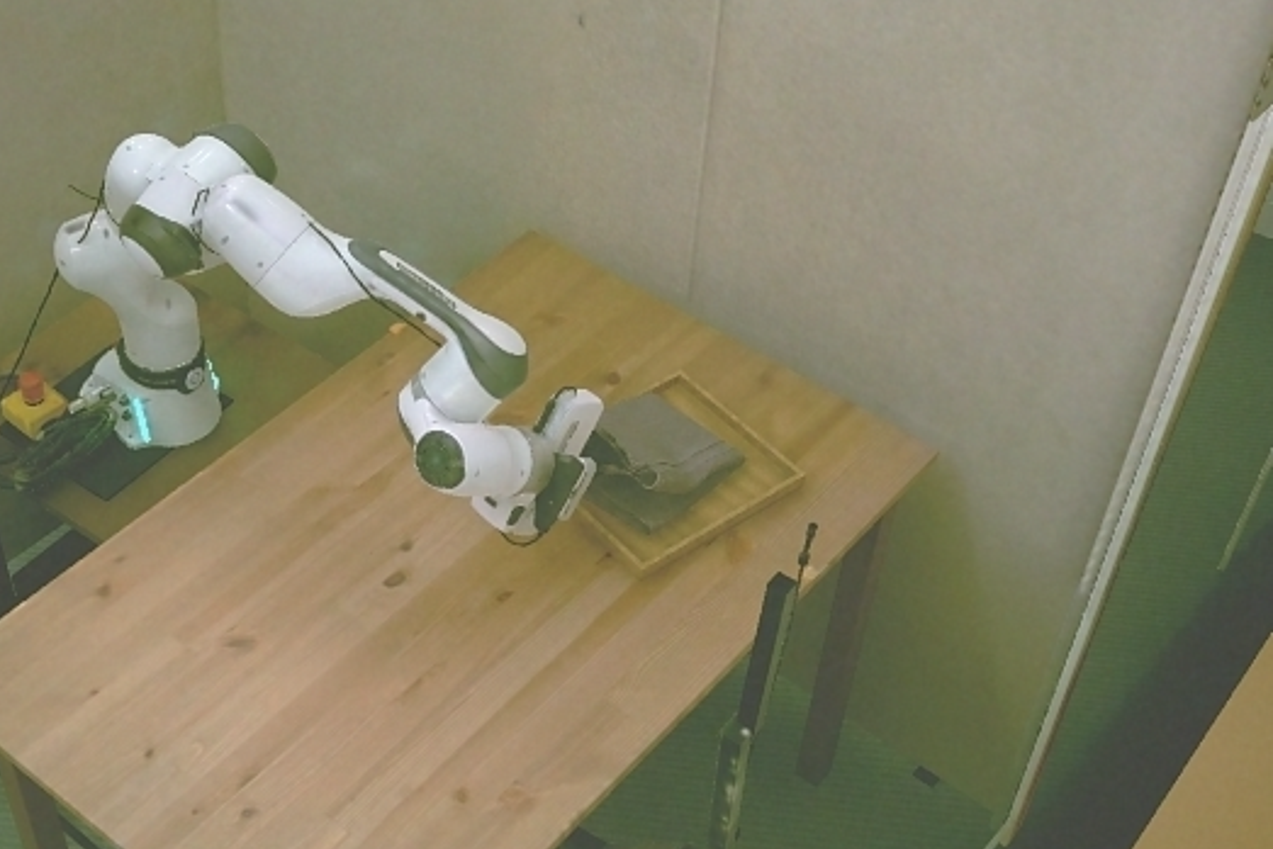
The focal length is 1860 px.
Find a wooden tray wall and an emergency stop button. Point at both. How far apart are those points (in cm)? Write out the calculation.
Wooden tray wall: at (738, 426), depth ≈ 258.9 cm
Emergency stop button: at (40, 397), depth ≈ 275.9 cm
Offset across the image ≈ 101.3 cm
Depth offset = 275.9 - 258.9 = 17.0 cm
Straight-line distance = sqrt(offset across the image^2 + depth offset^2) = sqrt(101.3^2 + 17.0^2) = 102.7 cm
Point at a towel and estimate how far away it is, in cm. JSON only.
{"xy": [643, 460], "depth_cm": 243.9}
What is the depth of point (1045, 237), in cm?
231.2
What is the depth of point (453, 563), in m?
2.439
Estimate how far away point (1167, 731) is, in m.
3.188
